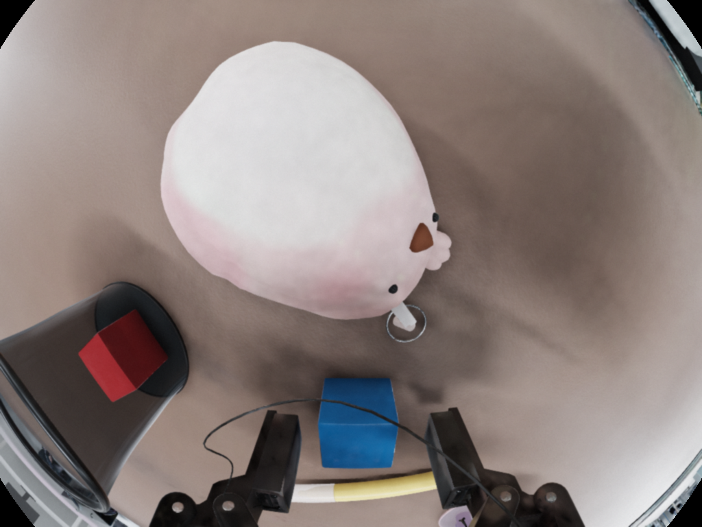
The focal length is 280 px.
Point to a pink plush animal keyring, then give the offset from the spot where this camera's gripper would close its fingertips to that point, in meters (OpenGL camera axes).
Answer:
(261,212), offset (-0.024, 0.089, 0.080)

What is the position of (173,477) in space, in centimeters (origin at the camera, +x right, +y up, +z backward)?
(-16.6, -20.1, -17.5)

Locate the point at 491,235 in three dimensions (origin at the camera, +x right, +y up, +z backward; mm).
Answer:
(67, 13, -123)

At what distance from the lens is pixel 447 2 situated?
0.10 metres

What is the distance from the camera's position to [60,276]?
0.426ft

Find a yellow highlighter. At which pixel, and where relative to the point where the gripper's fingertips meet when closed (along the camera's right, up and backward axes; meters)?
[422, 484], offset (0.043, -0.073, -0.016)

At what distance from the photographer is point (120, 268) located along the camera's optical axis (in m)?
0.13

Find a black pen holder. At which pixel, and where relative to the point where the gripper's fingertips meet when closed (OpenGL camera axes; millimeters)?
(70, 364), offset (-112, 41, 70)

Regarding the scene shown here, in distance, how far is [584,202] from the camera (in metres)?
0.12

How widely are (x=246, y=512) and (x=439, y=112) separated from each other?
173 mm

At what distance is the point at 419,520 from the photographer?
18.3 cm

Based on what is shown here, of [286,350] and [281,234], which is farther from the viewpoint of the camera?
[286,350]

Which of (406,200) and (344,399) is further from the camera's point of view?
(344,399)

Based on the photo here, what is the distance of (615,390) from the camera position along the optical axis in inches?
5.95

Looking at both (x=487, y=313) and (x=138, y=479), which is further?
(x=138, y=479)

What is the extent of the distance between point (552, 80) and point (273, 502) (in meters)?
0.24

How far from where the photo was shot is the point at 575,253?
0.408 ft

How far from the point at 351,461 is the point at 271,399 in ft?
0.19

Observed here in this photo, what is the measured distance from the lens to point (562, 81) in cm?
10.2

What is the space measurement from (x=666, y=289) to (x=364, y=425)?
265mm
